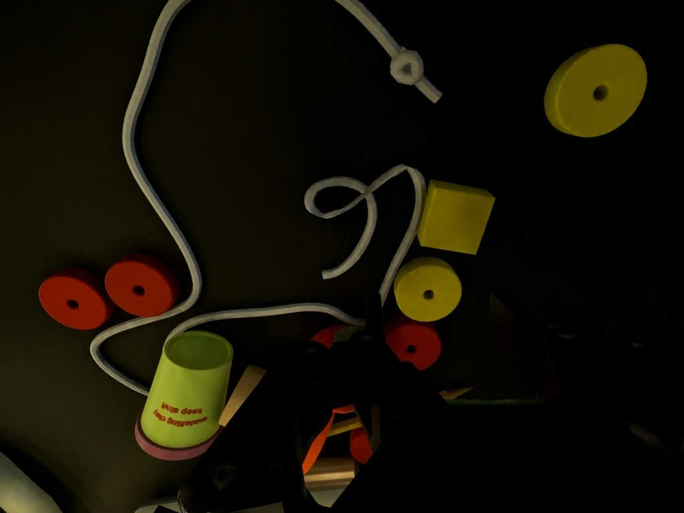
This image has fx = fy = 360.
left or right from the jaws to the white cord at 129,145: left
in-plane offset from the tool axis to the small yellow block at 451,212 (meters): 0.007 right, 0.043 up
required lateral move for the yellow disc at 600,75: right
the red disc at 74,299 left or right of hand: left
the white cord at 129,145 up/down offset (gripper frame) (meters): 0.071 up
